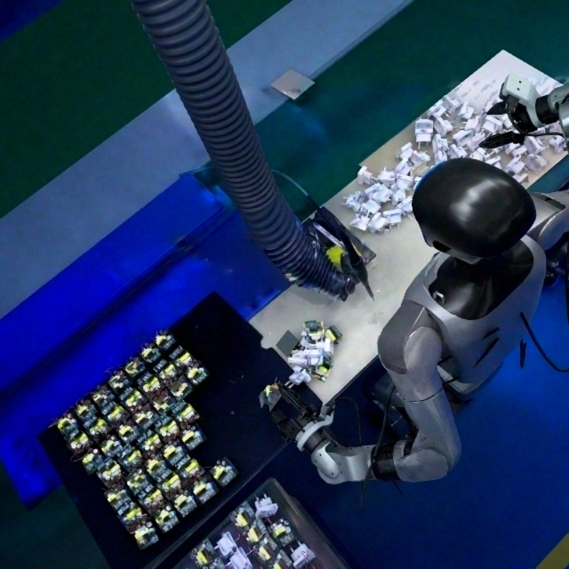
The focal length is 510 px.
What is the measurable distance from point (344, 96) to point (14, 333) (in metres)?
1.057

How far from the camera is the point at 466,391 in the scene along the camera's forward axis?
3.357 feet

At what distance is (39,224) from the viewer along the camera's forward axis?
4.686 ft

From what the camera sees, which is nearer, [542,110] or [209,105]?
[209,105]

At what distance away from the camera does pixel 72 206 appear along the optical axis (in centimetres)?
143.4

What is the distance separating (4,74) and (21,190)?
1.802 ft

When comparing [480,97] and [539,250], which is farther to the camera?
[480,97]

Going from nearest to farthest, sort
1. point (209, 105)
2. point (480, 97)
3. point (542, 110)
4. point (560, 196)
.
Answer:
point (209, 105), point (560, 196), point (542, 110), point (480, 97)

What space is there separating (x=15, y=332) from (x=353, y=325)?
2.674 ft

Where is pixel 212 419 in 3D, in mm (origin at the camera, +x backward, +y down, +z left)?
(-1093, 287, 154)

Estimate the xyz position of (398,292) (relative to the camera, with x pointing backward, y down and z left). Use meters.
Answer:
(-1.141, 0.019, -0.254)

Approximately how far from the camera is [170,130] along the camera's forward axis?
4.898 feet

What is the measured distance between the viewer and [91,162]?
1496 millimetres

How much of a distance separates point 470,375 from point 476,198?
387 mm

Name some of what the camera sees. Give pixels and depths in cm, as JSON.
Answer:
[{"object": "blue panel", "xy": [118, 253], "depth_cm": 129.5}, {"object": "black ribbed hose", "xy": [252, 198], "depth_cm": 90.5}]

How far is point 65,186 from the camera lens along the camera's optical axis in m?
1.474

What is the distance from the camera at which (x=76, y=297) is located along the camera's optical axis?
1261 millimetres

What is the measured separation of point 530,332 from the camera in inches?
31.63
